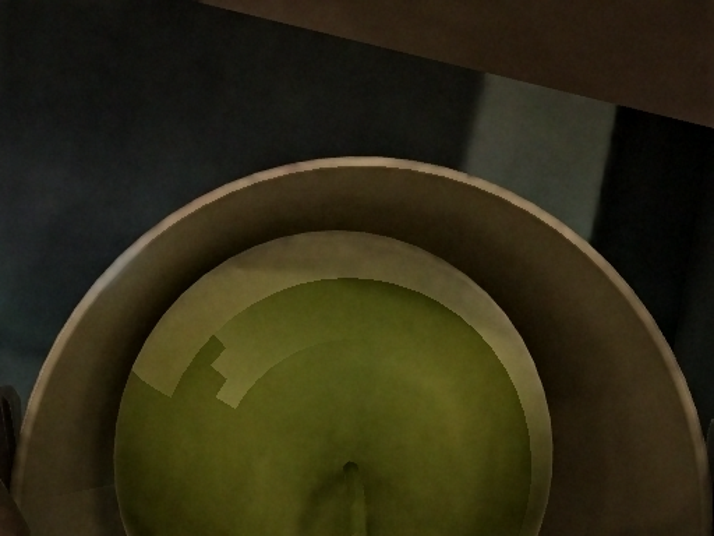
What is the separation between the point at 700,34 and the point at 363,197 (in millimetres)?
66

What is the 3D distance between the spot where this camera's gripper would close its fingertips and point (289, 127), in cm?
19.0

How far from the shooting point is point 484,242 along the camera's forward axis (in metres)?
0.132

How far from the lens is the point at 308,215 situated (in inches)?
5.23

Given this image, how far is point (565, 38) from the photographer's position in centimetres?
7.7

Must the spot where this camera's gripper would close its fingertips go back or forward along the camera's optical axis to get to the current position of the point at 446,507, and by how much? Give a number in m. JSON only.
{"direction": "back", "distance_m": 0.036}

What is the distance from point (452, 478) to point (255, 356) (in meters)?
0.033

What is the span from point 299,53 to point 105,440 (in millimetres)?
217

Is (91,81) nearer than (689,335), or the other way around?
(689,335)

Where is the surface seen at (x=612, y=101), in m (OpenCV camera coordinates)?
(0.030, -0.020, 0.088)

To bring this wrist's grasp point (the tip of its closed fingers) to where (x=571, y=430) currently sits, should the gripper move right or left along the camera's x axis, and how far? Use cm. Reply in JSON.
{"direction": "right", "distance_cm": 4.1}

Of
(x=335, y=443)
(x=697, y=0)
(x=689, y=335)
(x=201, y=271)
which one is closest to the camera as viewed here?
(x=697, y=0)

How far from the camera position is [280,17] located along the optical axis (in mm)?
89

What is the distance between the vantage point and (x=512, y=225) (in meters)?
0.122

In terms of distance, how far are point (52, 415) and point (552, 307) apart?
0.087 metres

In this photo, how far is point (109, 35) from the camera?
1.021 feet

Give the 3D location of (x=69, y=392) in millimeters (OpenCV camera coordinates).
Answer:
(-46, 20, 118)

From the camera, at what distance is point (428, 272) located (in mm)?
116

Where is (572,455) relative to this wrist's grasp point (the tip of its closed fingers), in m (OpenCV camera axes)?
(0.041, 0.006, 0.005)

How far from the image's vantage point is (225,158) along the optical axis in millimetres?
301

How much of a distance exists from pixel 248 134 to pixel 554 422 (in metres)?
0.196

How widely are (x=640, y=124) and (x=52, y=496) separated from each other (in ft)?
0.883

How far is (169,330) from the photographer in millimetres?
113

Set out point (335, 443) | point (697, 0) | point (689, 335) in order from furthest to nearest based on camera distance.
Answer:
point (689, 335) → point (335, 443) → point (697, 0)

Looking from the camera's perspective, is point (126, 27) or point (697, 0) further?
point (126, 27)

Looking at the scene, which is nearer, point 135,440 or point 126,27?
point 135,440

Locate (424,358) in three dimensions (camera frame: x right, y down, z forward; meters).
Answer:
(0.010, 0.013, 0.105)
